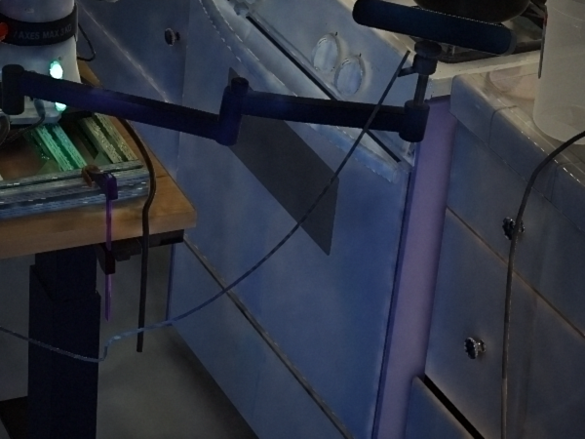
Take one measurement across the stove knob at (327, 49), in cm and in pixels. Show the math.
True size: about 5.4 cm
Opposite edges: (318, 69), (334, 37)
Size in the image = sqrt((334 - 318)^2 + (69 - 37)^2) = 36 px
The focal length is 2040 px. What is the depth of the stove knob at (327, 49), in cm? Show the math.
Depth = focal length * true size / size in the image = 2040 * 5.4 / 36 = 306.0 cm
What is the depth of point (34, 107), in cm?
289.6
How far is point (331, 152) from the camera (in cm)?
311.3
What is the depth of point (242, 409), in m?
3.60
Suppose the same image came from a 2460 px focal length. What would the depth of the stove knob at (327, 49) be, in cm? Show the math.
Depth = focal length * true size / size in the image = 2460 * 5.4 / 36 = 369.0 cm
